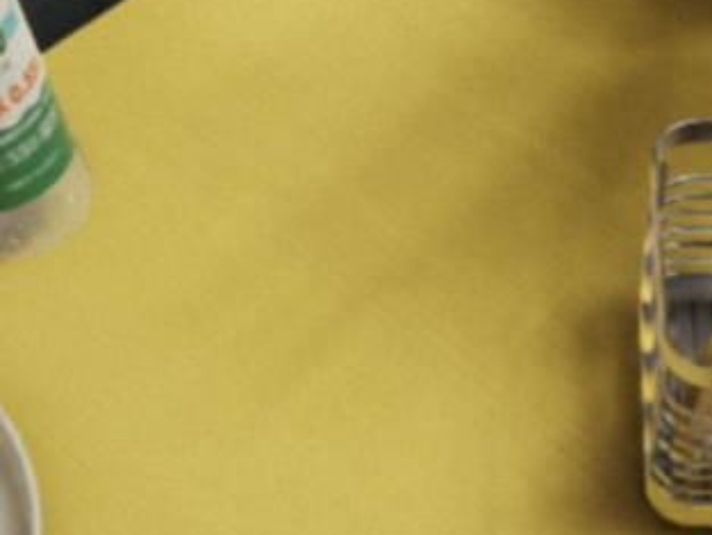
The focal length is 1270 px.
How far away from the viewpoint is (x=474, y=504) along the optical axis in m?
0.453

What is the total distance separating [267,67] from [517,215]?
5.99 inches

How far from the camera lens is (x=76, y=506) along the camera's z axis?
47.3 cm

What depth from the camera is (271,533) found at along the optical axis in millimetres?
456

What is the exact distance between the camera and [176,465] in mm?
479

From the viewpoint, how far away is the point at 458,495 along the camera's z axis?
0.456 metres

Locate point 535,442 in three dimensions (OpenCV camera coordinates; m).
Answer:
(0.067, 0.065, 0.465)

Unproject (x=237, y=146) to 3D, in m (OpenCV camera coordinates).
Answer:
(-0.053, -0.054, 0.581)

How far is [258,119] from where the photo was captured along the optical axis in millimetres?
590

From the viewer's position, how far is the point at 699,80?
57.2 cm

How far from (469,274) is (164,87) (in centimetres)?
18.6

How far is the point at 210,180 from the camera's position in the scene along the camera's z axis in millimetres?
569
